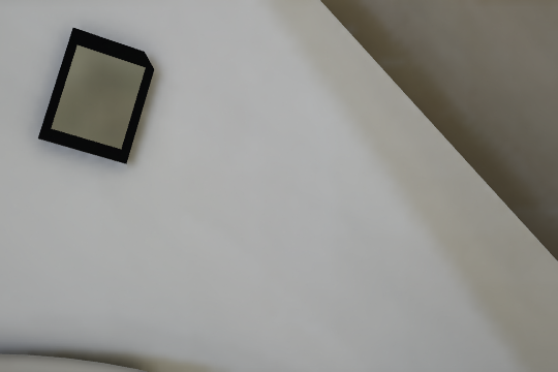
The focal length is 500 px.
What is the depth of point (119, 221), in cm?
14.0
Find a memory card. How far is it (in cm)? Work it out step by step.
Pixel: (120, 88)
Opposite edges: (82, 151), (114, 41)
Size in the image = √((114 - 82)² + (151 - 41)²) = 115 px
Real size ≈ 3.2 cm
Distance = focal length · real size / size in the image = 500 · 3.2 / 115 = 13.9 cm
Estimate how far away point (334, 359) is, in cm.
15.4
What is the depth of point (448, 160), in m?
0.166
